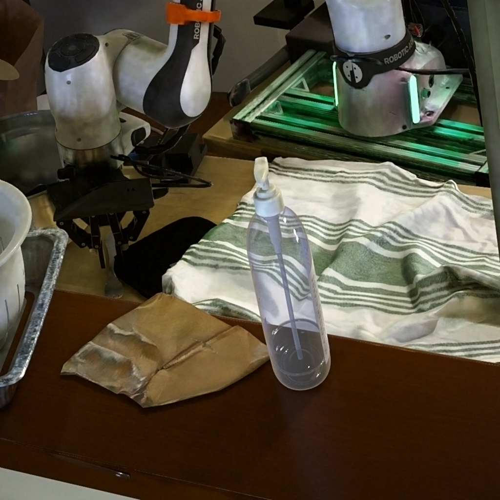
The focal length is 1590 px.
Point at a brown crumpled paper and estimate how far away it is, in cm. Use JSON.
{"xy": [162, 349], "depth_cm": 183.5}
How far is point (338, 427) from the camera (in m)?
1.674
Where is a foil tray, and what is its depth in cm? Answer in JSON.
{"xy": [42, 262], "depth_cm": 199.2}
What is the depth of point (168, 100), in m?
2.050
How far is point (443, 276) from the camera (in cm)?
205.2
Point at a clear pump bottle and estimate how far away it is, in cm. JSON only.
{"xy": [281, 272], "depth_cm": 163.7}
